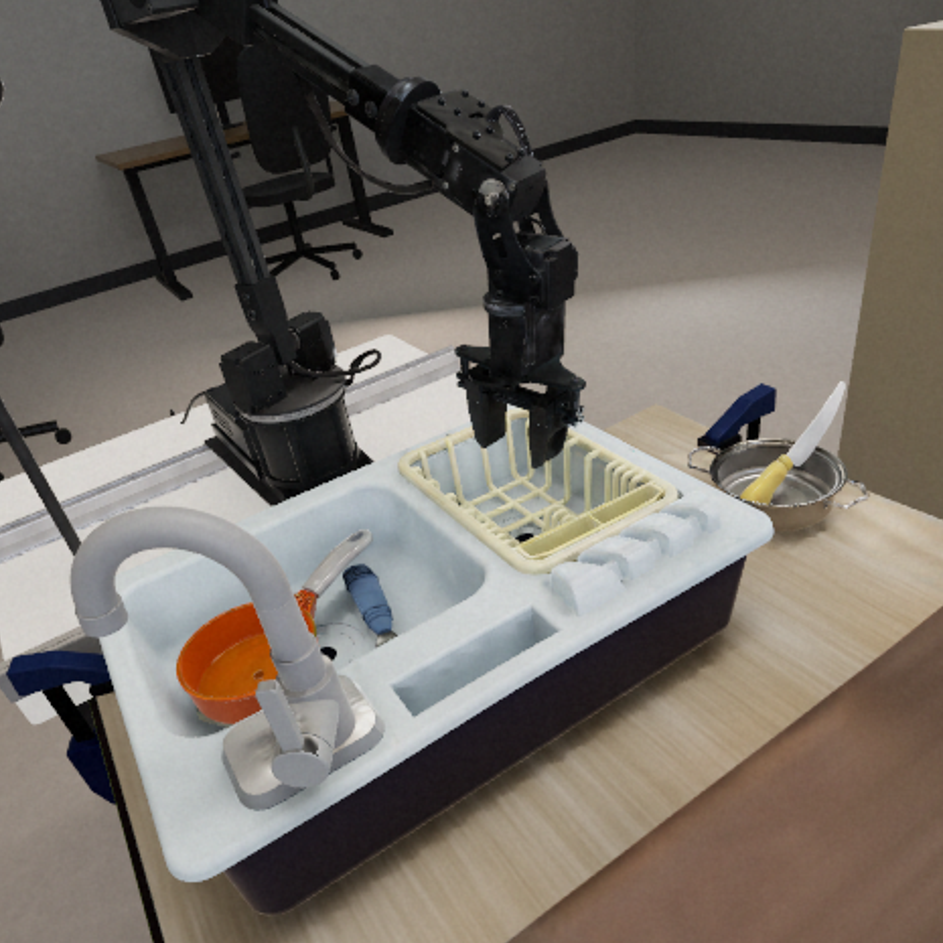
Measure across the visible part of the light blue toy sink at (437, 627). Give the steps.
True span ≈ 39.3 cm
Opposite edges: (129, 740), (758, 510)
Span in the image = √((758 − 129)² + (740 − 510)²) = 670 px
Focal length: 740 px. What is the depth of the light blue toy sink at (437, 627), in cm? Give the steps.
Depth = focal length × true span / span in the image = 740 × 39.3 / 670 = 43.4 cm
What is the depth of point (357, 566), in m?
0.573
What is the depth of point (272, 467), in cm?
67.0
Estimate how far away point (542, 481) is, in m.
0.635
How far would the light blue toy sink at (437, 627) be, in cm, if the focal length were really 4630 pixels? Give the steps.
Depth = focal length × true span / span in the image = 4630 × 39.3 / 670 = 271.6 cm
